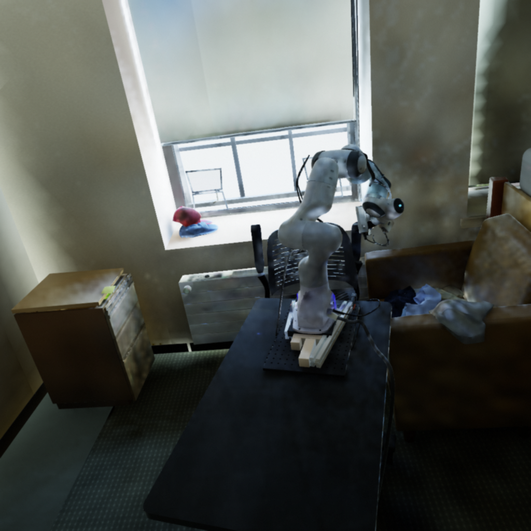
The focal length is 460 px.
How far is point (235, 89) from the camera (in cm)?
271.7
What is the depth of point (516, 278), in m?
1.974
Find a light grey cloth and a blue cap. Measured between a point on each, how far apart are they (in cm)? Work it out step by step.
Light grey cloth: pixel (448, 311), depth ~ 185.8 cm
Blue cap: pixel (182, 232), depth ~ 290.2 cm
Offset in the image plane ~ 133.2 cm
Depth offset = 290.2 - 185.8 = 104.4 cm
Total distance = sqrt(offset in the image plane**2 + depth offset**2) = sqrt(133.2**2 + 104.4**2) = 169.2 cm
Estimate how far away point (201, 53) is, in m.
2.639
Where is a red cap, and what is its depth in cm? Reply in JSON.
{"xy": [186, 213], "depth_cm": 289.1}
